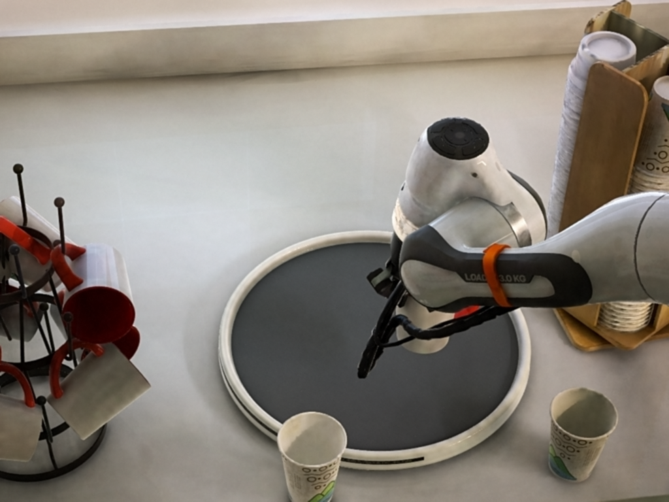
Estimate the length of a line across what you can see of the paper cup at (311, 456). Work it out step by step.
Real size ≈ 7.5 cm
Opposite edges: (282, 456), (341, 456)
Apparent size = 341 − 282 = 59 px
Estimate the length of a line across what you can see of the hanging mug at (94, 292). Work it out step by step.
Real size ≈ 13.2 cm
Opposite edges: (85, 245), (104, 343)
Apparent size = √((104 − 85)² + (343 − 245)²) = 100 px
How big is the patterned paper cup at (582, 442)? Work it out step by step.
Real size ≈ 12.9 cm
Opposite edges: (582, 480), (584, 387)
Apparent size = √((584 − 582)² + (480 − 387)²) = 93 px
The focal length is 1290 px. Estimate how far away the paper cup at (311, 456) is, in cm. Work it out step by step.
Distance = focal length × real size ÷ apparent size = 1290 × 7.5 ÷ 59 = 164.0 cm
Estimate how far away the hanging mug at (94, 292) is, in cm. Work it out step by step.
Distance = focal length × real size ÷ apparent size = 1290 × 13.2 ÷ 100 = 170.3 cm
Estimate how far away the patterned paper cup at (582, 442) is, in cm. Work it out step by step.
Distance = focal length × real size ÷ apparent size = 1290 × 12.9 ÷ 93 = 178.9 cm
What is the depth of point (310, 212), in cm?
214.4
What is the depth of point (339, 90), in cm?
239.7
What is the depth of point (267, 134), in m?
2.293
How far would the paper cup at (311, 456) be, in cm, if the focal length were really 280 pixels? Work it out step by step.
Distance = focal length × real size ÷ apparent size = 280 × 7.5 ÷ 59 = 35.6 cm
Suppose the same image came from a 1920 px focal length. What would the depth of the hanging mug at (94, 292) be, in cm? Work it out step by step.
Distance = focal length × real size ÷ apparent size = 1920 × 13.2 ÷ 100 = 253.4 cm
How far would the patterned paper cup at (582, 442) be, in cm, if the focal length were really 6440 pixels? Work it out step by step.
Distance = focal length × real size ÷ apparent size = 6440 × 12.9 ÷ 93 = 893.3 cm
